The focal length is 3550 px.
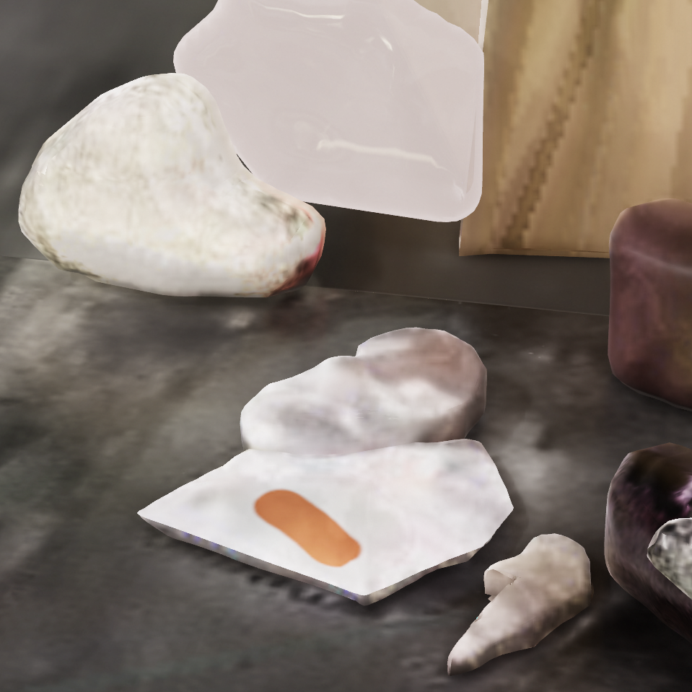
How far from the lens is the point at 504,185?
1.20m

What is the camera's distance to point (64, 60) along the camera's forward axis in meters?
1.34

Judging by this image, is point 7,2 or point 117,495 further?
point 7,2

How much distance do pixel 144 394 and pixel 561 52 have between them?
18.5 centimetres

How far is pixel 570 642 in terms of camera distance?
1.00 m

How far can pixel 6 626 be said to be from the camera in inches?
39.41

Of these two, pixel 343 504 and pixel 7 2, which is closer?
pixel 343 504

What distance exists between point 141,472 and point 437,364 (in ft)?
0.32

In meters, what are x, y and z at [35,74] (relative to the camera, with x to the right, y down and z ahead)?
(-0.116, -0.101, 1.324)

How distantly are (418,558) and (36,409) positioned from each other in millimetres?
152

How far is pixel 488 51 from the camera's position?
1169mm

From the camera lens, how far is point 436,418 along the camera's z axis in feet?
3.54

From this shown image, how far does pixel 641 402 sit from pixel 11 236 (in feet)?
0.76

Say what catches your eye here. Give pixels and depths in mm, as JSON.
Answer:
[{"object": "white packet", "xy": [400, 496], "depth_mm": 1045}]

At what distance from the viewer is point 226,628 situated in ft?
3.29

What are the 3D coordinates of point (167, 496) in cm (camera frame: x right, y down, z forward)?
(-5.2, 4.4, 104.4)

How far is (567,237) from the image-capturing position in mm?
1207

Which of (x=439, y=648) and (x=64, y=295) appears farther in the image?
(x=64, y=295)
